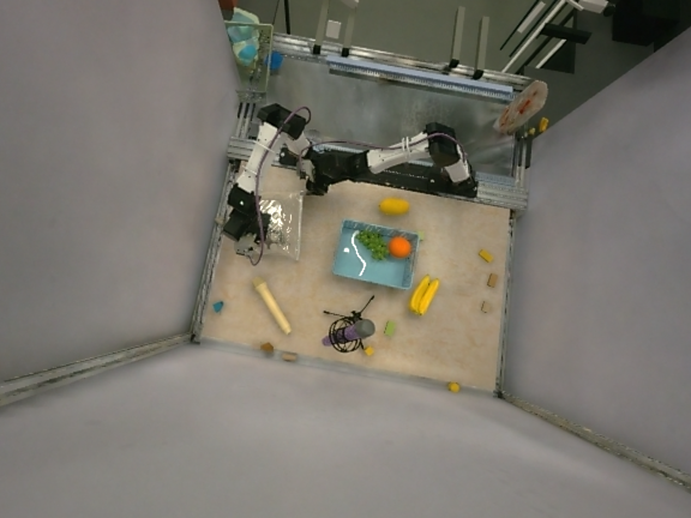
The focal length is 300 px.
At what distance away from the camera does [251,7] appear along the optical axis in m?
1.275

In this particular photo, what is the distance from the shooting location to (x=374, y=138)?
4.233 feet

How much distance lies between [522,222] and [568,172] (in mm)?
243

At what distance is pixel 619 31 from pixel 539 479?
1.848m

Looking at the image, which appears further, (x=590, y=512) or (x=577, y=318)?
(x=577, y=318)

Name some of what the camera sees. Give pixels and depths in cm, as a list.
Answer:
- light blue plastic basket (362,269): 116.5 cm
- black microphone stand (359,318): 94.3 cm
- yellow bananas (419,305): 114.5 cm

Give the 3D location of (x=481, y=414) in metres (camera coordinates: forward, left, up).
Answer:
(0.911, -0.377, -0.447)

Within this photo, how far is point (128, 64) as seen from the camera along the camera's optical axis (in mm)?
532

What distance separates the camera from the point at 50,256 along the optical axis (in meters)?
0.430

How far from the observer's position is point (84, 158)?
0.465 metres

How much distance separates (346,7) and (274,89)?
1.516m

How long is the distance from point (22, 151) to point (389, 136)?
1.190 meters

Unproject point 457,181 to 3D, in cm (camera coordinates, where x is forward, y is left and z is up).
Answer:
(112.2, -38.5, 28.1)

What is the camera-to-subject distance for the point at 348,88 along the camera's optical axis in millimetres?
1309

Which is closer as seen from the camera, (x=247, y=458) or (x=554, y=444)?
(x=247, y=458)

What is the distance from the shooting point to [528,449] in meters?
0.700

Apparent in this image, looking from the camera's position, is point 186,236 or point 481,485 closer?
point 481,485

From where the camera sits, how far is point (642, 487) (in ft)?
2.049
